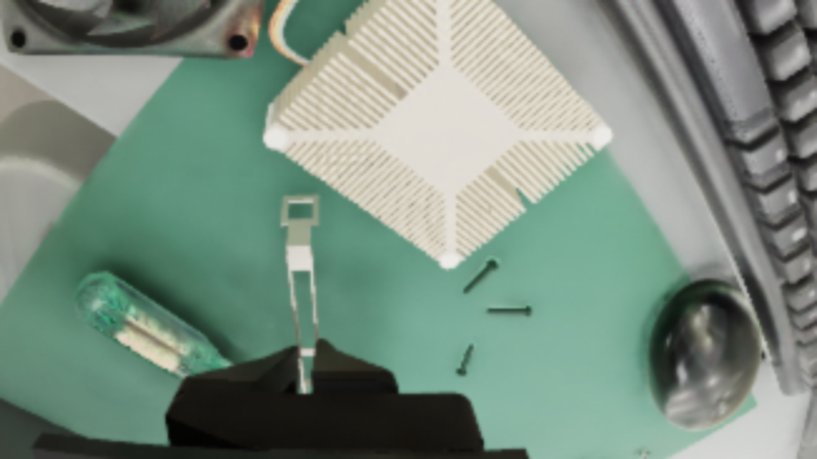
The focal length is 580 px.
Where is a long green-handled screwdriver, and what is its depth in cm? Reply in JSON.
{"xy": [189, 349], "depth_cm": 22.3}
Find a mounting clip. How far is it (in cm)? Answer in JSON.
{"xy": [301, 247], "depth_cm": 17.2}
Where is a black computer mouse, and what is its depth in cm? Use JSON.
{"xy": [682, 372], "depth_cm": 24.6}
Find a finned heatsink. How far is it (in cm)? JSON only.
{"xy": [404, 134], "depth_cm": 15.5}
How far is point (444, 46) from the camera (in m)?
0.14
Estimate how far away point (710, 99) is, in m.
0.16
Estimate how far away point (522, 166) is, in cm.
16.4
